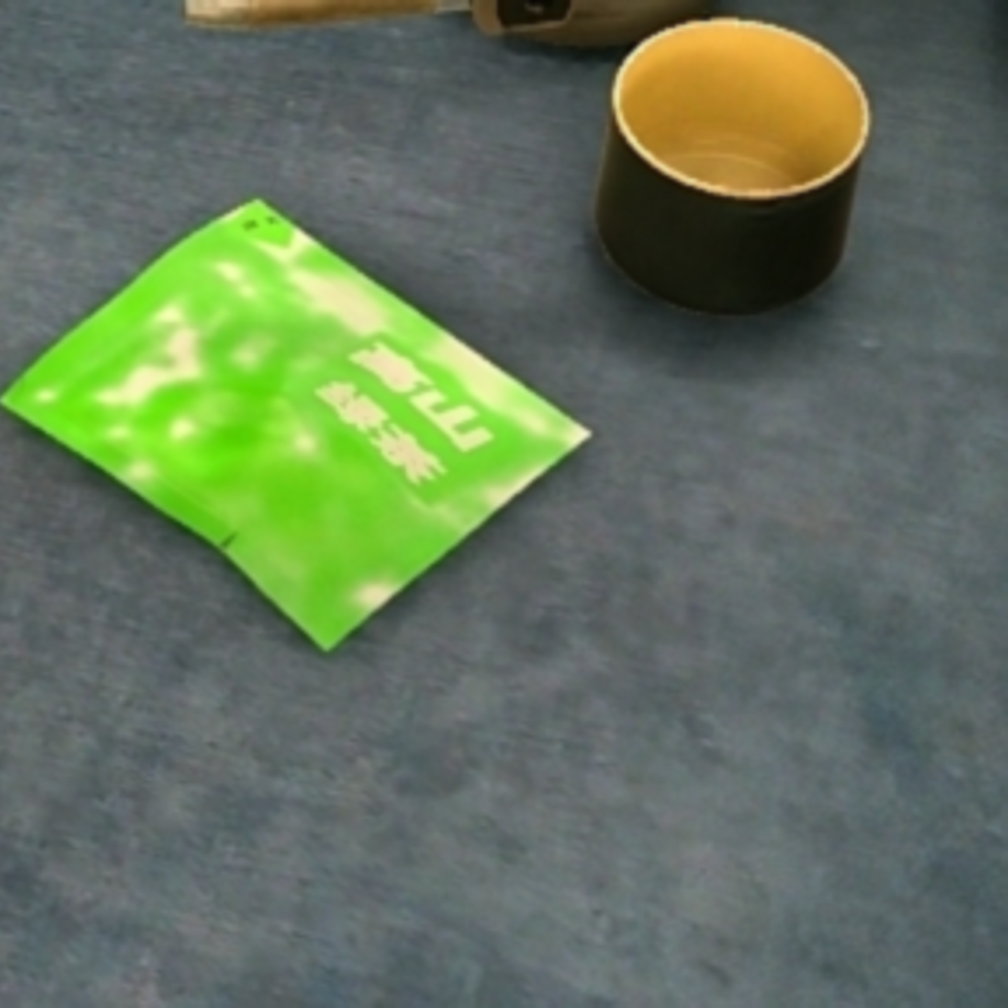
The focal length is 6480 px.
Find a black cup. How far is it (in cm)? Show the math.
Pixel: (743, 110)
Edge pixels: (703, 314), (756, 25)
Size in pixels = sqrt((756 - 703)**2 + (314 - 25)**2) = 294 px
True size ~ 6.8 cm
Distance = focal length * true size / size in pixels = 6480 * 6.8 / 294 = 149.9 cm
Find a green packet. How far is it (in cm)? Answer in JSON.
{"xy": [355, 411], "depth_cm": 140.9}
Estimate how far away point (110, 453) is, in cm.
140.0
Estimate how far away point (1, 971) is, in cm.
130.3
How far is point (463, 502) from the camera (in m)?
1.40
